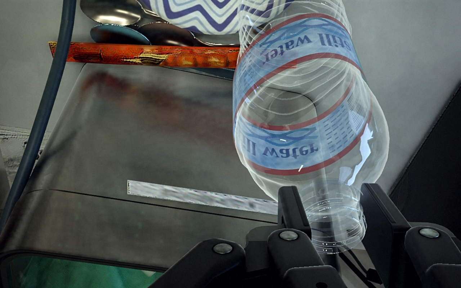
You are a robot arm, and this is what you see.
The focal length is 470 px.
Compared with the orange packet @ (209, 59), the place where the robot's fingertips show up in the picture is lower.
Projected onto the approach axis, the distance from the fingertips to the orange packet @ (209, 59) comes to 0.25 meters.
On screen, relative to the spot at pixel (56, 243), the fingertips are higher.
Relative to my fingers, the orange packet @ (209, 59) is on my left.
